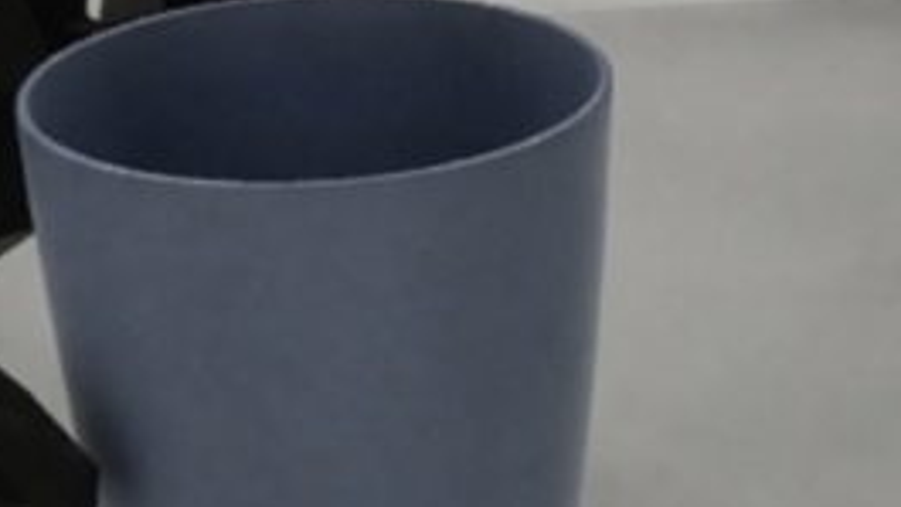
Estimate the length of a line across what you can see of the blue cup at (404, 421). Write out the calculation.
True span ≈ 6.8 cm
Endpoints: (71, 421), (591, 421)
Span in the image = 591 - 71 = 520 px
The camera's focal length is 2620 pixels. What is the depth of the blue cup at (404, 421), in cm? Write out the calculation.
Distance = focal length * true span / span in the image = 2620 * 6.8 / 520 = 34.3 cm
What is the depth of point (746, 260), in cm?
55.0
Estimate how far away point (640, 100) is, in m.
0.64
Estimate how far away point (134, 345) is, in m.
0.32
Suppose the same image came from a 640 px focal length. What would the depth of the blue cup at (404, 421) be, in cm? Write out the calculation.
Distance = focal length * true span / span in the image = 640 * 6.8 / 520 = 8.4 cm
